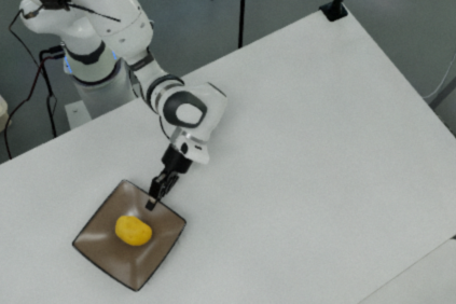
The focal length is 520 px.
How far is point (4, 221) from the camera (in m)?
1.347
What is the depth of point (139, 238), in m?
1.281
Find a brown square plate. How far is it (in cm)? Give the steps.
Position in the image: (107, 259)
Endpoints: (97, 210), (163, 260)
Span in the image = √((163 − 97)² + (260 − 210)²) = 83 px
Real span ≈ 21.4 cm
Distance from the camera = focal length × real span / span in the image = 520 × 21.4 / 83 = 134.1 cm
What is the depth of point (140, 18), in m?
1.093
